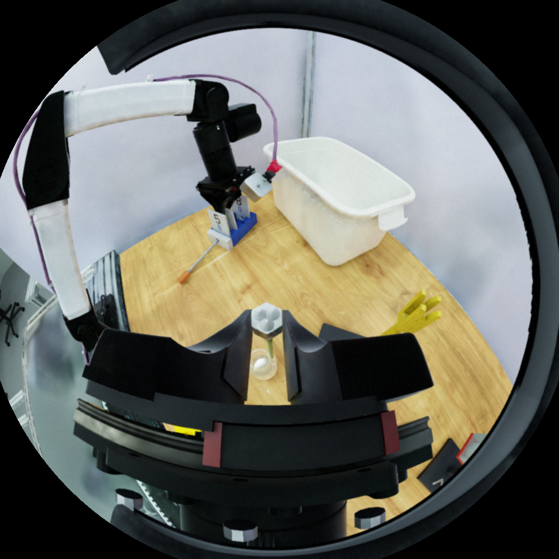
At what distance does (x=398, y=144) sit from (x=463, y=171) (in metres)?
0.173

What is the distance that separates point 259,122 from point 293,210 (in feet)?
0.724

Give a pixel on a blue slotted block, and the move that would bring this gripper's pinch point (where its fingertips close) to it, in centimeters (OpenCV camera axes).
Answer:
(229, 241), offset (-10.7, -10.9, 31.6)

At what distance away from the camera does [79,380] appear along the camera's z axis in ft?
0.920

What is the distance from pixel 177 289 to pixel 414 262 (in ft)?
1.973

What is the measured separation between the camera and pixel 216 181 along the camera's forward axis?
1.088 feet

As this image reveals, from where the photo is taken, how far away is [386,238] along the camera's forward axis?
51.3 cm

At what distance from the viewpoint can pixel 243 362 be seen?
4.19 inches

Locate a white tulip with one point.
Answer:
(269, 326)

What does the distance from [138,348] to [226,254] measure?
1.514 feet

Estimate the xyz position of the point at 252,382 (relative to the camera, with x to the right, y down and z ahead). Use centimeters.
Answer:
(-4.7, 18.1, 32.5)

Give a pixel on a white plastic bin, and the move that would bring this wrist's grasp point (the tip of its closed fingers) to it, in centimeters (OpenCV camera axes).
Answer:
(317, 178), offset (13.0, -34.0, 44.3)

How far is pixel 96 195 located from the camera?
0.349 metres

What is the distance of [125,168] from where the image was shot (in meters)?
0.360

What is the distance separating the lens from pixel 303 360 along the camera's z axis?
0.208 ft

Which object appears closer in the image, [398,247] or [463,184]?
[463,184]

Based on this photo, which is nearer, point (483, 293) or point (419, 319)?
point (419, 319)

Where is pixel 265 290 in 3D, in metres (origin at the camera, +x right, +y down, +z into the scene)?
(-0.030, 0.022, 0.425)

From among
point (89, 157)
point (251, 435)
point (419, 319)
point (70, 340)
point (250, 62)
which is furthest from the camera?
point (70, 340)

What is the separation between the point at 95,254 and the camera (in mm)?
453
